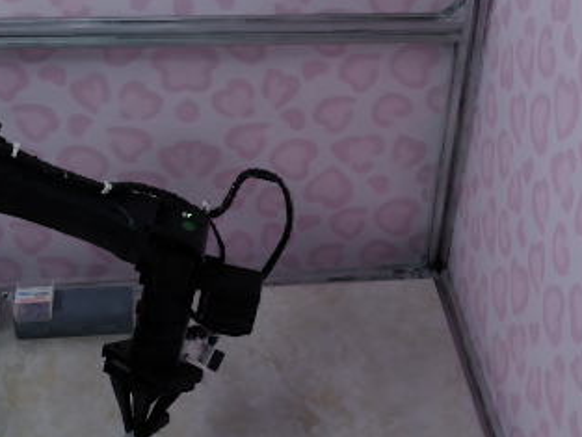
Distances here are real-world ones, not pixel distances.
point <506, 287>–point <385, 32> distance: 37cm
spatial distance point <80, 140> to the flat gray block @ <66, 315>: 24cm
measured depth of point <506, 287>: 141cm
